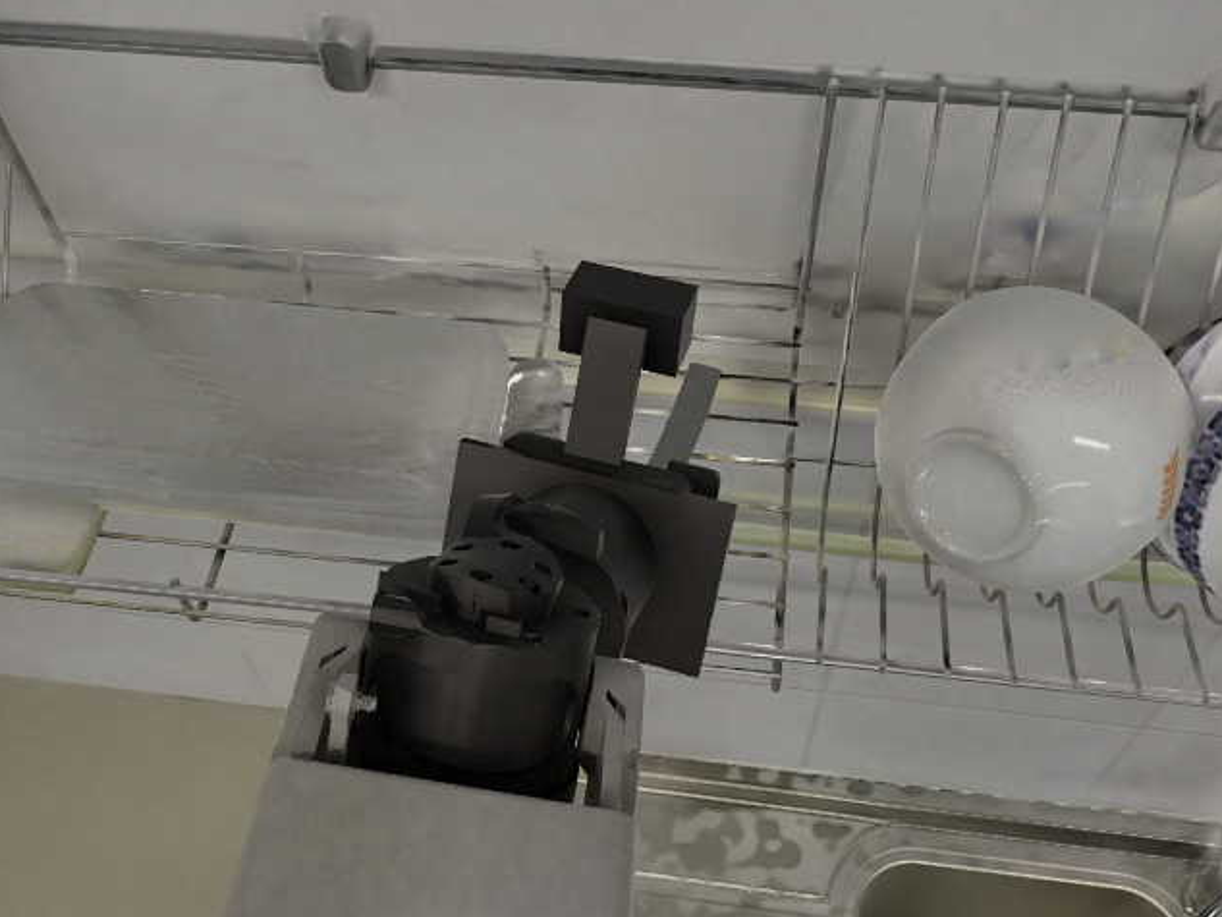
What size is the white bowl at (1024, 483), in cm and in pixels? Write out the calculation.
Physical span ~ 13.1 cm
Opposite edges: (923, 551), (1143, 332)
Apparent span = sqrt((1143 - 923)**2 + (551 - 332)**2) = 310 px
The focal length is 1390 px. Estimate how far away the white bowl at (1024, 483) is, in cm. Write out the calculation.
Depth = focal length * physical span / apparent span = 1390 * 13.1 / 310 = 58.7 cm
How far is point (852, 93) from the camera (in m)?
0.604
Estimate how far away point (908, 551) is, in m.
0.848
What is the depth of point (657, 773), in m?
1.287
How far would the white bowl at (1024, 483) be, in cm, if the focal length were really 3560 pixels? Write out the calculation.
Depth = focal length * physical span / apparent span = 3560 * 13.1 / 310 = 150.4 cm
